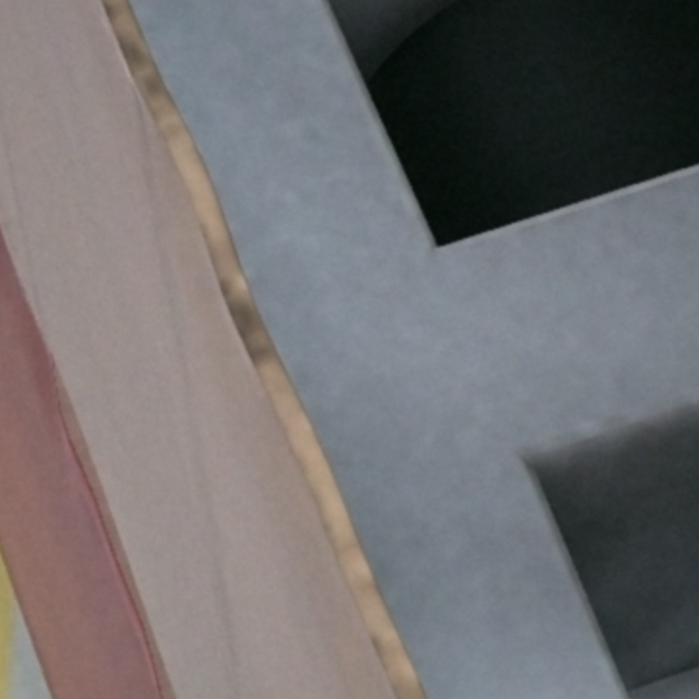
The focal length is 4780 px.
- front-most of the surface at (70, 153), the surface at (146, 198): the surface at (146, 198)
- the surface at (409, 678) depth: 299 mm
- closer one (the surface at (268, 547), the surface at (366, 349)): the surface at (268, 547)
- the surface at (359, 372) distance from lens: 507 mm
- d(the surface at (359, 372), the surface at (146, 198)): 167 mm
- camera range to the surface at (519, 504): 499 mm
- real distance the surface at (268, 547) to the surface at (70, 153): 68 mm
